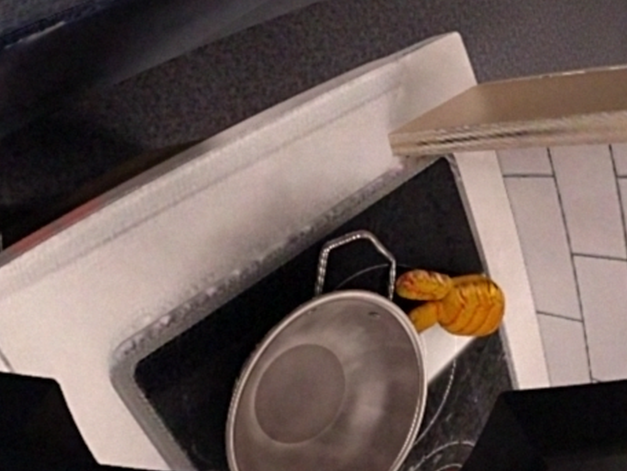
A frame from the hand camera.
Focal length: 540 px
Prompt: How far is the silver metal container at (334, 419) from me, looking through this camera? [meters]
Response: ~0.235 meters

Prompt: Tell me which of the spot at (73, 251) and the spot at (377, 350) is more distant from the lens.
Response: the spot at (377, 350)

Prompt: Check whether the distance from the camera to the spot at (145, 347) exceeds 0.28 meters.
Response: no

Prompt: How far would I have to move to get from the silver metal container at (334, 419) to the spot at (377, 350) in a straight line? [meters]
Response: ~0.038 meters

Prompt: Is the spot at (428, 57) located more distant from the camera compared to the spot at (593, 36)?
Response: no

